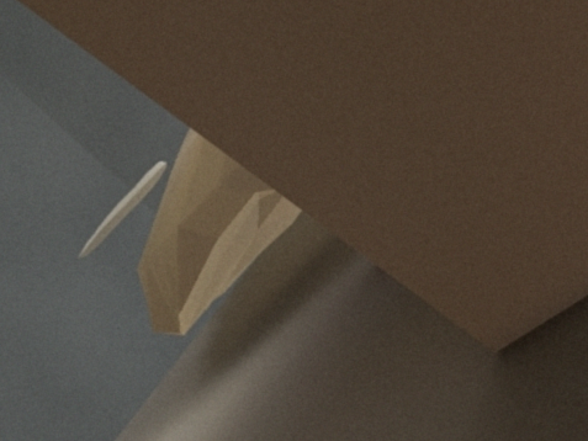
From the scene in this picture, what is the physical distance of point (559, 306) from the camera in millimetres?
125

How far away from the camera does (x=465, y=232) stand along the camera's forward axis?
0.396 ft

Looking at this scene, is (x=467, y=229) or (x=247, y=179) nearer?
(x=467, y=229)

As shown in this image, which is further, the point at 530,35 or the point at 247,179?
the point at 247,179

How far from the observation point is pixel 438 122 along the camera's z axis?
111 mm

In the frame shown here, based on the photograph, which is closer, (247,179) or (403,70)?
(403,70)

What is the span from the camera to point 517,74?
105 millimetres

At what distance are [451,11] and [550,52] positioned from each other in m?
0.012

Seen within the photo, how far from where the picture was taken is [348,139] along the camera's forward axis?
116 millimetres

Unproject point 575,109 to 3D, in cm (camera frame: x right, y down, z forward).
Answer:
(3.4, -1.4, 10.5)

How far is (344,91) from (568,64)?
27mm

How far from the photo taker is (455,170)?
0.377 ft

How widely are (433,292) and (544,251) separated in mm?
18

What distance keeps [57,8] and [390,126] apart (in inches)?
1.62

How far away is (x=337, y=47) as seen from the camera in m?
0.108

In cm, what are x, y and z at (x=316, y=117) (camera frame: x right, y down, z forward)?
(0.3, -1.3, 11.5)

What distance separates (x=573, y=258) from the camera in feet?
0.392

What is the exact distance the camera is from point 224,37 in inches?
4.36

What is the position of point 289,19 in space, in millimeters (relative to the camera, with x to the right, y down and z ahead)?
(0, -23, 107)

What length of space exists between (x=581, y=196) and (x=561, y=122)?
0.45 inches
